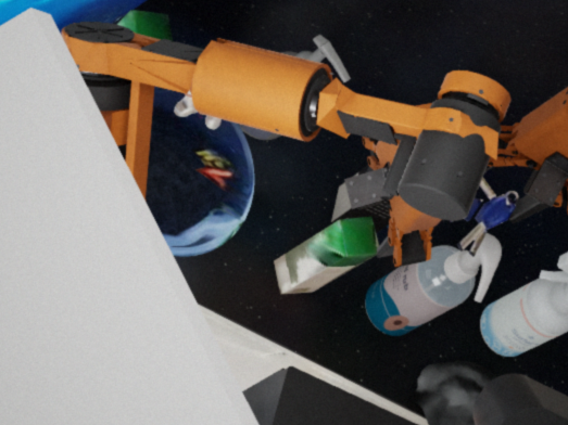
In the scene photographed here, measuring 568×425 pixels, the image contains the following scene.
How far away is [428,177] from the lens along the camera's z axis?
1138 mm

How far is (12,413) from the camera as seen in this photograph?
1.997ft

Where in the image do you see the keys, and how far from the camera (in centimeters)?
[493, 216], 157.3 centimeters

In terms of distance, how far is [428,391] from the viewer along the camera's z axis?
1.751m

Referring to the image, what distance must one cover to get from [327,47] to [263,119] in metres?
0.457

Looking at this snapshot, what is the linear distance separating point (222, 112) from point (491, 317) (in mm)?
666

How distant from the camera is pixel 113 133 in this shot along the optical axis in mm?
1284

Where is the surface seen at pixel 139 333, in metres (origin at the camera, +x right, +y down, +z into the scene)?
(-0.053, 0.044, 0.598)

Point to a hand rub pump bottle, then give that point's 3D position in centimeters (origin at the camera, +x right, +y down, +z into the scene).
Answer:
(406, 303), at (12.8, 9.4, 169.4)

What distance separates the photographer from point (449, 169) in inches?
44.83

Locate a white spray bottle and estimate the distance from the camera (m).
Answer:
(530, 310), 1.741 m

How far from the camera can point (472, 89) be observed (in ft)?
3.808

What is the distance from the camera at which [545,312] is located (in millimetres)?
1732

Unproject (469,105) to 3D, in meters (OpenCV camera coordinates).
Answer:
(0.132, -0.076, 1.155)

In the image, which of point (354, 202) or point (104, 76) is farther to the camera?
point (354, 202)

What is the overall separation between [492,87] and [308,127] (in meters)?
0.141

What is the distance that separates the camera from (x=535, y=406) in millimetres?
878

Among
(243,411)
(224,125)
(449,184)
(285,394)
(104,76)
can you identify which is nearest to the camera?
(243,411)

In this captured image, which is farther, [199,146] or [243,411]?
[199,146]

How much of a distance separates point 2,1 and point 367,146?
1.260 ft
